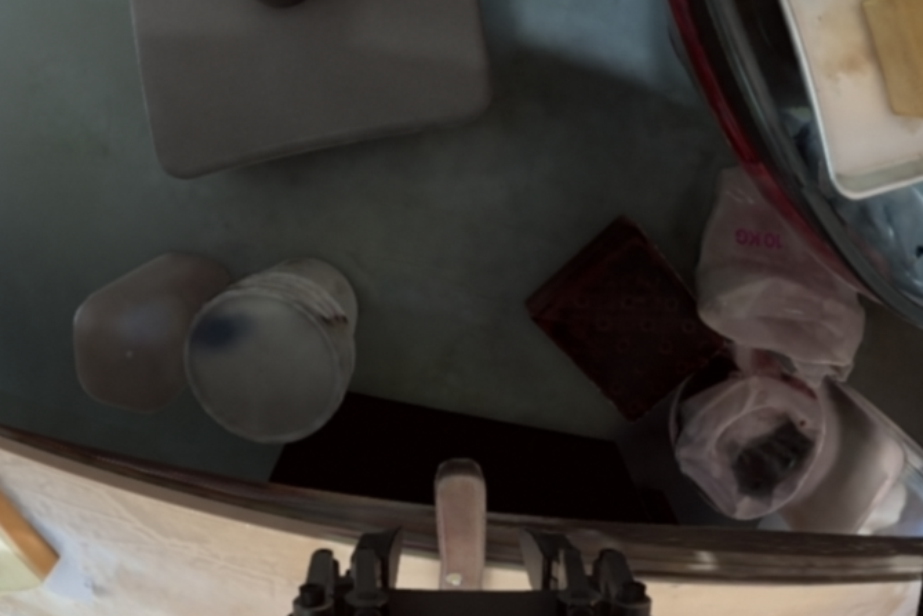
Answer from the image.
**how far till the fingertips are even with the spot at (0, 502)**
2.0 cm.

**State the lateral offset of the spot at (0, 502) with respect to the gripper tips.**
29.1 cm to the left.

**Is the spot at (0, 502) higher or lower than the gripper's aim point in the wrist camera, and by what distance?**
1.1 cm down.

